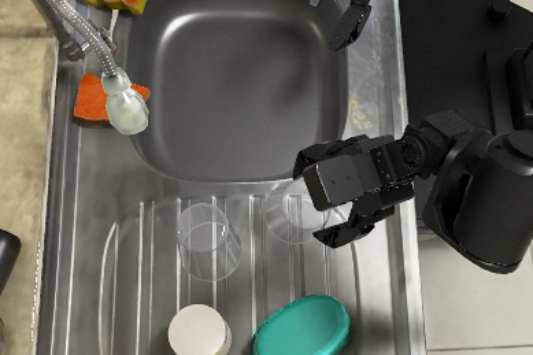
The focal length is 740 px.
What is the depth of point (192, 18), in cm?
129.8
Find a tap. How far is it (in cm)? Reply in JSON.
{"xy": [129, 119], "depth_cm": 74.1}
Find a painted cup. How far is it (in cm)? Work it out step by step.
Position in the image: (187, 339)
Opposite edges: (177, 354), (221, 317)
Size in the image = √((221 − 177)² + (354 − 317)²) = 57 px
Real size ≈ 7.1 cm
Distance = focal length × real size / size in the image = 740 × 7.1 / 57 = 92.2 cm
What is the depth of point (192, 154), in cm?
122.3
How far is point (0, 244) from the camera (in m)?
0.799
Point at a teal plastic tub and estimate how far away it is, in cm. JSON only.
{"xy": [291, 347], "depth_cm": 97.6}
